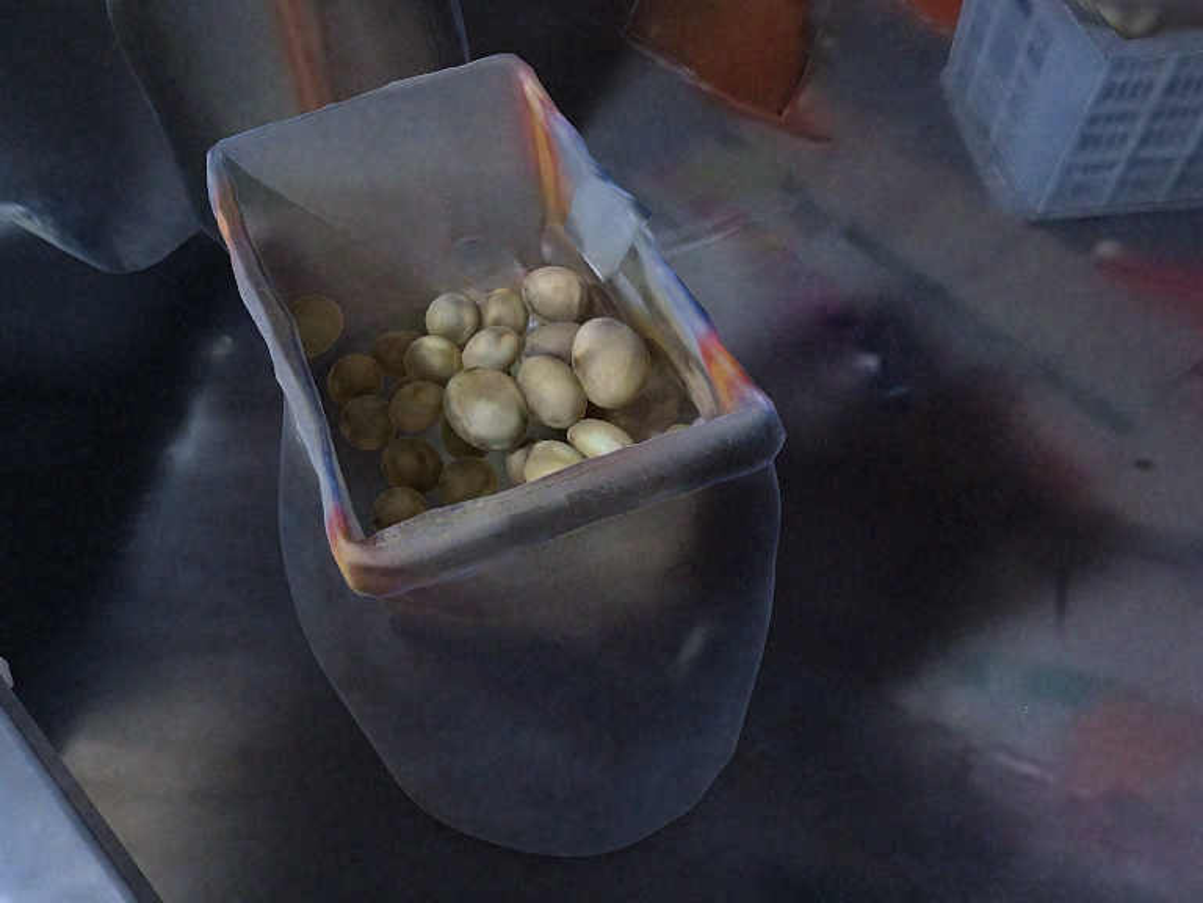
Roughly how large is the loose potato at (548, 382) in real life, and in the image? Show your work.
Real size ≈ 4.9 cm
Endpoints: (536, 356), (570, 427)
Size in pixels = sqrt((570 - 536)^2 + (427 - 356)^2) = 79 px
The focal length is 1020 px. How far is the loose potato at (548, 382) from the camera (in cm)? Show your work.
Distance from the camera = focal length * real size / size in pixels = 1020 * 4.9 / 79 = 63.3 cm
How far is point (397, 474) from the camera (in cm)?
60.8
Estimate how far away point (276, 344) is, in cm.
47.8
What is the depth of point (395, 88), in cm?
56.5
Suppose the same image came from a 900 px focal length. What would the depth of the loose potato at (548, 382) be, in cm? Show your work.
Distance from the camera = focal length * real size / size in pixels = 900 * 4.9 / 79 = 55.8 cm
